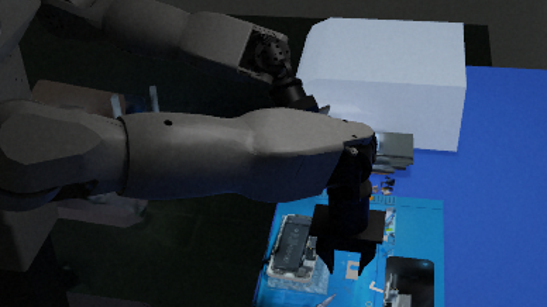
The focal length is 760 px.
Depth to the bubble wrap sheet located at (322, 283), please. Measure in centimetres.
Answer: 119.9
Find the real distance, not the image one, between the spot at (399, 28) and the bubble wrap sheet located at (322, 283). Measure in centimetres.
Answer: 59.3
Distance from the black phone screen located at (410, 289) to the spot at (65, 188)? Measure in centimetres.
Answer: 57.5
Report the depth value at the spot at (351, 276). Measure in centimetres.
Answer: 120.9
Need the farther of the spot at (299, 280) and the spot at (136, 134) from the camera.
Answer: spot at (299, 280)
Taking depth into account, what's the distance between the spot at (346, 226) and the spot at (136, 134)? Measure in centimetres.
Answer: 35.3
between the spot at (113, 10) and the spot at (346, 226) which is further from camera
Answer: spot at (113, 10)
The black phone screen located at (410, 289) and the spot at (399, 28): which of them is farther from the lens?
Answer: spot at (399, 28)
